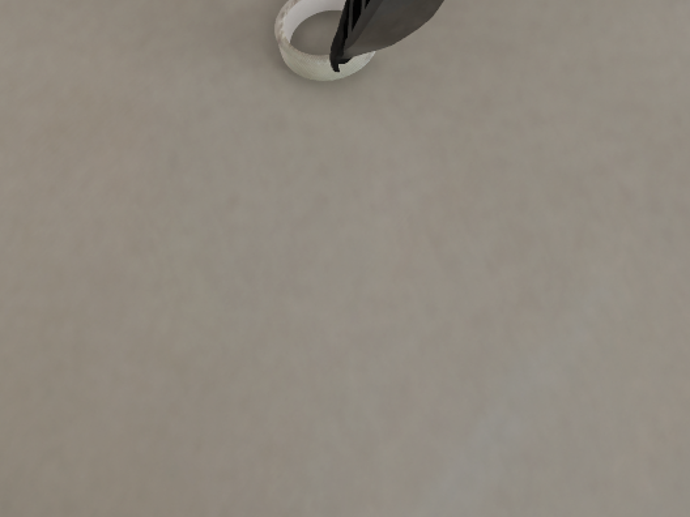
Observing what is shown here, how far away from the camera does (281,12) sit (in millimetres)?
291

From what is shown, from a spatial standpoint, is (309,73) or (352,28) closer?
(352,28)

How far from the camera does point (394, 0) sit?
21.2cm

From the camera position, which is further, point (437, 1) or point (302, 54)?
point (302, 54)

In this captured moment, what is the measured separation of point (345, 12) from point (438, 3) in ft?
0.11

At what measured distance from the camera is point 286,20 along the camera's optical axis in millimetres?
291

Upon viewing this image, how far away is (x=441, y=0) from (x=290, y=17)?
96mm

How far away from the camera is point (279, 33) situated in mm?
286

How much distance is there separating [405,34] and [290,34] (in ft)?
0.27

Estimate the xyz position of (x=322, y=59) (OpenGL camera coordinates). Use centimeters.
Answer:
(-1.0, 8.6, -27.7)

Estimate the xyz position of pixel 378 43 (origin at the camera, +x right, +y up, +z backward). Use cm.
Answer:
(1.2, 8.0, -23.9)

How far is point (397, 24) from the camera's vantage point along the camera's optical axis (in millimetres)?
226

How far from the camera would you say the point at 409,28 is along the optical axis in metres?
0.23

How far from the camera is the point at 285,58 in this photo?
0.29 meters

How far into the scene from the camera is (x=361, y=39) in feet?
0.76

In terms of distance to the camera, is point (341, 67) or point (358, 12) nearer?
point (358, 12)

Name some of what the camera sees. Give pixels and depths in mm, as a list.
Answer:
- clear tape roll (288, 21): 293 mm
